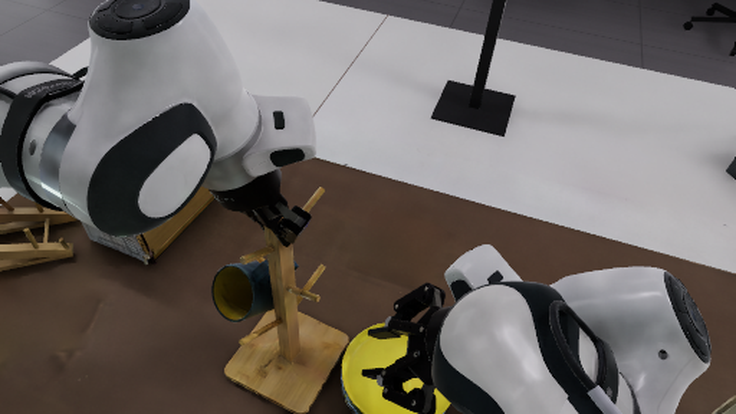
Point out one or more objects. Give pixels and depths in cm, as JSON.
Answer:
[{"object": "teal mug", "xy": [230, 286], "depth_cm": 79.1}, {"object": "wooden mug rack", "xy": [285, 345], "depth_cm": 83.9}]

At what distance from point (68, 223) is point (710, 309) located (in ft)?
4.247

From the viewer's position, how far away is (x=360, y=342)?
2.868 ft

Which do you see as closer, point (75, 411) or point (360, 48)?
point (75, 411)

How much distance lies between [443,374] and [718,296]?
95.0cm

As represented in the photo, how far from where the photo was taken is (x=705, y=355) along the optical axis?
357 millimetres

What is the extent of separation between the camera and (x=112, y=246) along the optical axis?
1.017m

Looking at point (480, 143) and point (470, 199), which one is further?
point (480, 143)

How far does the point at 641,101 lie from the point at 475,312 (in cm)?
143.1

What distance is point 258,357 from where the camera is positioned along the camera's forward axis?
2.854 ft

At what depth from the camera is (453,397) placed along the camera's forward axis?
315mm

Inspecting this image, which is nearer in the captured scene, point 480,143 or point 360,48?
point 480,143

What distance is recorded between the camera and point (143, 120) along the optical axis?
356 millimetres

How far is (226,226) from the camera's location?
108.4cm

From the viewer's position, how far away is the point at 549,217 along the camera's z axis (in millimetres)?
1153

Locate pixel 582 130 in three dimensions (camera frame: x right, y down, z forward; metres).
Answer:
(0.578, -0.207, 1.390)

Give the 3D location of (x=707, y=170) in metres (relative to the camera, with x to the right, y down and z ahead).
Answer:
(0.854, -0.092, 1.298)

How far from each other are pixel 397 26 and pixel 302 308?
3.763 ft
